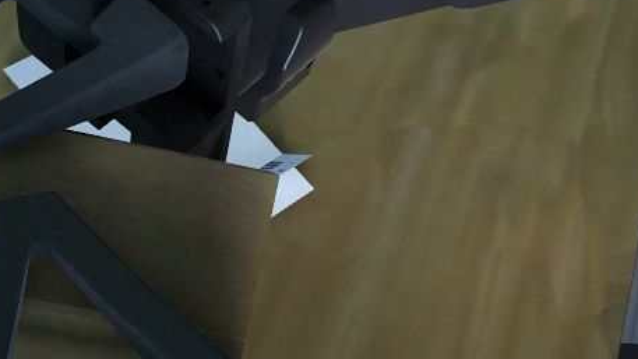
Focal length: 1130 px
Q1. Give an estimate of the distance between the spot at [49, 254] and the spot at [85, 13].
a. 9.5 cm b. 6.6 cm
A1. b

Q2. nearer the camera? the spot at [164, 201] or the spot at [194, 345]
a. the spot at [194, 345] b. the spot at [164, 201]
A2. a

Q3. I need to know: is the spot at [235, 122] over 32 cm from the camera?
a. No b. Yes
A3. b

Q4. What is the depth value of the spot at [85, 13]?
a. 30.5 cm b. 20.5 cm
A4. a

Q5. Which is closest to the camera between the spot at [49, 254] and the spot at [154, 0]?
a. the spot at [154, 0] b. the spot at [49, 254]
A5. b

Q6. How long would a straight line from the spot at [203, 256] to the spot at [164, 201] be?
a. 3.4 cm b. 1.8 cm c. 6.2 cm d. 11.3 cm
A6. b

